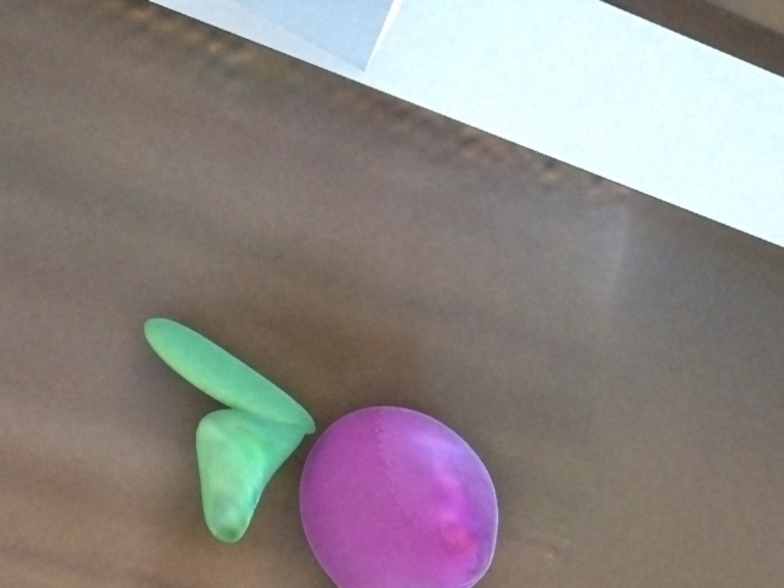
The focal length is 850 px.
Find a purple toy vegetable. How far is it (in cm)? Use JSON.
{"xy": [430, 504], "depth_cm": 20.2}
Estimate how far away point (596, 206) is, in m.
0.25
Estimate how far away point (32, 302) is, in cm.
23.5
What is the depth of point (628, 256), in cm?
25.6
